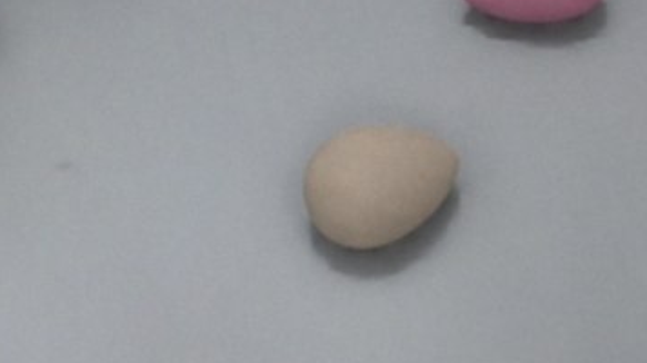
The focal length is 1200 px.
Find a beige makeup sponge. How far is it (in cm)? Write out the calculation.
Position in the image: (340, 176)
Edges: (323, 232), (423, 132)
Apparent size = √((423 − 323)² + (232 − 132)²) = 141 px
True size ≈ 4.6 cm
Distance from the camera = focal length × true size / apparent size = 1200 × 4.6 / 141 = 39.1 cm
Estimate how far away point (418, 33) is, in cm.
45.8
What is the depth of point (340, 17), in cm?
46.5
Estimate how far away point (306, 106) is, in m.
0.441
